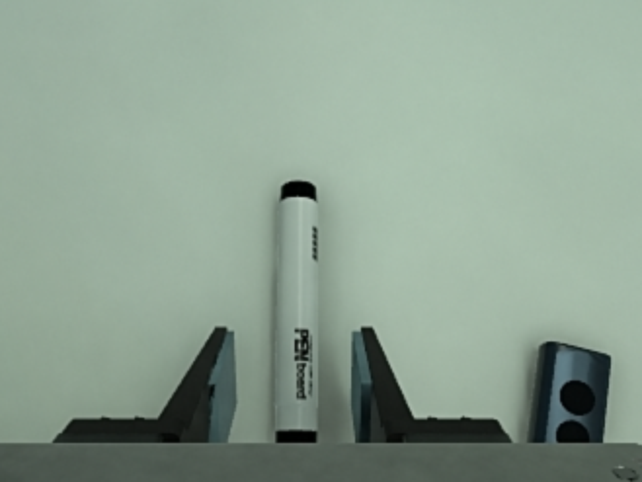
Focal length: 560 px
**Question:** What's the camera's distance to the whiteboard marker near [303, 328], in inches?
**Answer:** Around 8.5 in.

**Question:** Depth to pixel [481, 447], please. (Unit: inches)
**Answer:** Looks like 4.4 in.

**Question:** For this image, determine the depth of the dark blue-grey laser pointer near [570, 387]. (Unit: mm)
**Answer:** Depth: 210 mm.

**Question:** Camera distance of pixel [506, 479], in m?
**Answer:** Approximately 0.103 m.

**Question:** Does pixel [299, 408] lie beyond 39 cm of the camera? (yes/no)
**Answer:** No

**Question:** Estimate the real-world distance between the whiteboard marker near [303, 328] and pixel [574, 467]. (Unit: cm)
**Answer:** Straight line: 12.2 cm.

